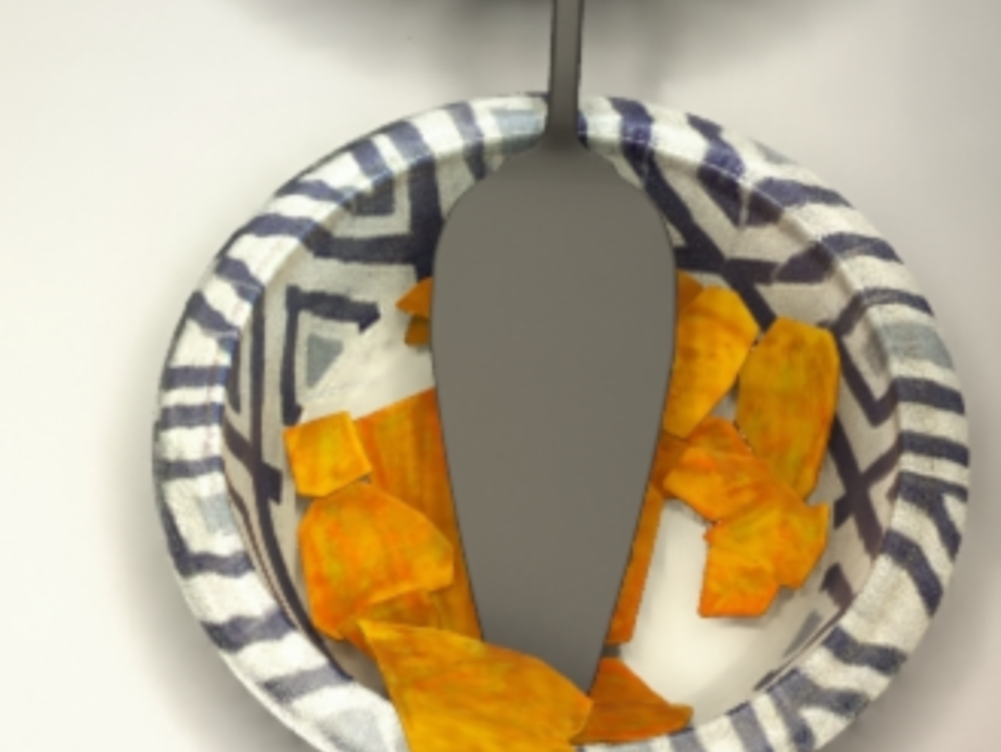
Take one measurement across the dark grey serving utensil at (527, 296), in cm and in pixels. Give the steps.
Real span ≈ 4.7 cm
Edge pixels: (432, 296), (677, 296)
Apparent span = 677 − 432 = 245 px
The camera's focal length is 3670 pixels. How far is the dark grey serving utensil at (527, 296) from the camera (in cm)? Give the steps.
Distance = focal length × real span / apparent span = 3670 × 4.7 / 245 = 70.4 cm
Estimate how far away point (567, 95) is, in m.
0.702
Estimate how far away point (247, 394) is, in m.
0.701
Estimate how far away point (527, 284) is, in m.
0.702
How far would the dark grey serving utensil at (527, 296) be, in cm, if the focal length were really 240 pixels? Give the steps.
Distance = focal length × real span / apparent span = 240 × 4.7 / 245 = 4.6 cm
